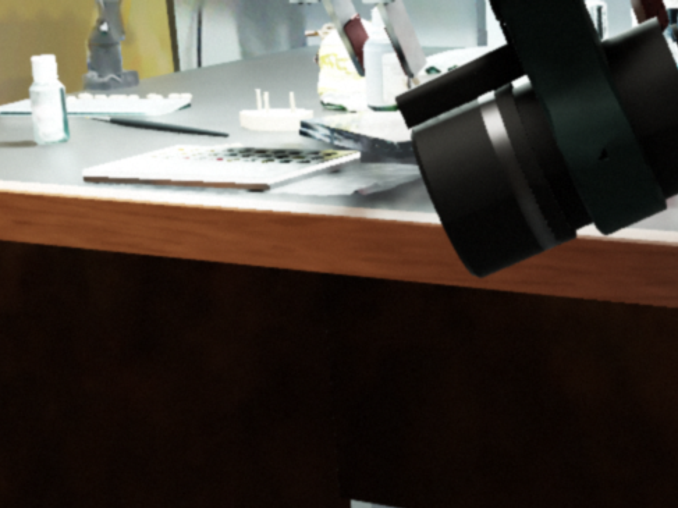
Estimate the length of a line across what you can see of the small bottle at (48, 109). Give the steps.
Real size ≈ 4.4 cm
Endpoints: (45, 82), (52, 144)
Size in the image = √((52 − 45)² + (144 − 82)²) = 62 px
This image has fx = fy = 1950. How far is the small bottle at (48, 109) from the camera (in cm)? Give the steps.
Distance = focal length × real size / size in the image = 1950 × 4.4 / 62 = 138.4 cm
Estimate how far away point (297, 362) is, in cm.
190.6
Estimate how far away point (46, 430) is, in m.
1.634
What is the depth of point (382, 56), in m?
1.297
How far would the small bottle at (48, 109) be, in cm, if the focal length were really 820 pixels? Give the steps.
Distance = focal length × real size / size in the image = 820 × 4.4 / 62 = 58.2 cm
